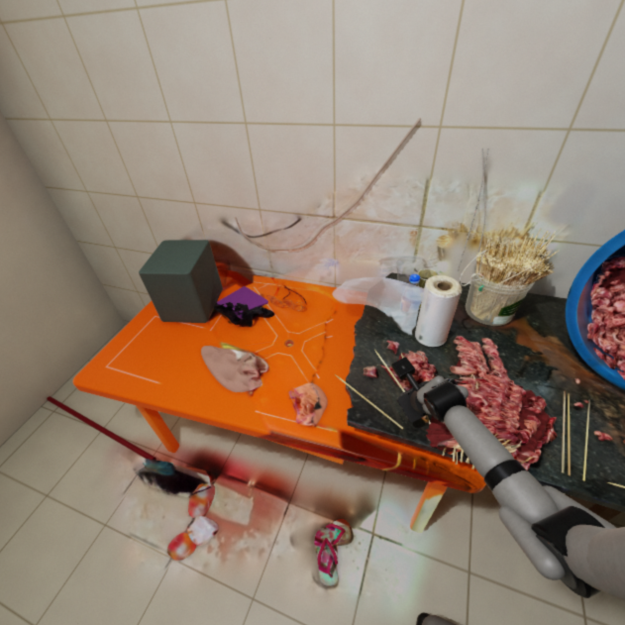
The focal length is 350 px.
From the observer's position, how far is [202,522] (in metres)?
1.429

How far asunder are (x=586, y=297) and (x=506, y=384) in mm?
385

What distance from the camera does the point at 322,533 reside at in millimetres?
1377

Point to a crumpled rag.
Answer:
(238, 372)

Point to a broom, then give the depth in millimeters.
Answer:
(163, 480), 1537 millimeters

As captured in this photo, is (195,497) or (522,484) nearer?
(522,484)

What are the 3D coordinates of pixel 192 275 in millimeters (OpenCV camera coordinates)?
(-428, -128, 1241)

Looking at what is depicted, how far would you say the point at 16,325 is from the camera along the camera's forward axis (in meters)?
1.732

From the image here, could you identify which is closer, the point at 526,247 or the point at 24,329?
the point at 526,247

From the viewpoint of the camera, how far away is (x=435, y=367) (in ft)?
3.380

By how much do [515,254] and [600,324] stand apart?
0.287 meters

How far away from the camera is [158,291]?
128.5cm

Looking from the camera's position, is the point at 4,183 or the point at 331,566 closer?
the point at 331,566

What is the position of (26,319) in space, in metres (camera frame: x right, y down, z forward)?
(-1.500, 0.039, 1.774)

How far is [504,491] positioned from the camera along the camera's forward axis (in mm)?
545

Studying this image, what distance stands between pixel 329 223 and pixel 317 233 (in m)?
0.070

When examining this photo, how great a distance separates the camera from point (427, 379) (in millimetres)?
986

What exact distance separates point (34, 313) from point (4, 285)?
20.6 centimetres

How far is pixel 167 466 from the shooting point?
1.526 meters

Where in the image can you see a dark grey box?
(176, 288)
